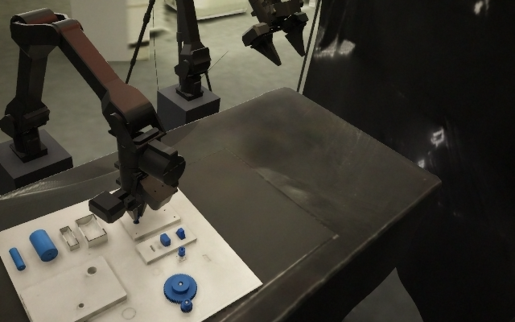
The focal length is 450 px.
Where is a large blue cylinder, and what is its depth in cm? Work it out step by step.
Position in the image: (39, 239)
Endpoints: (34, 231), (52, 259)
Size in the image = sqrt((52 - 34)**2 + (259 - 231)**2) = 33 px
Physical size ~ 6.6 cm
Distance = focal length * physical size / size in the image = 450 * 6.6 / 33 = 90.0 cm
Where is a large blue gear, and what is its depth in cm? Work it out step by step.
Position in the image: (191, 286)
Endpoints: (163, 288), (197, 288)
Size in the image = 197 - 163 = 34 px
Physical size ~ 6.2 cm
Distance = focal length * physical size / size in the image = 450 * 6.2 / 34 = 82.1 cm
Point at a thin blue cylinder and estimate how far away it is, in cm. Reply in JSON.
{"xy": [19, 265], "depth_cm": 81.6}
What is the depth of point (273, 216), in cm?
103.7
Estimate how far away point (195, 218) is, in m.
0.989
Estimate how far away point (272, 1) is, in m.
1.034
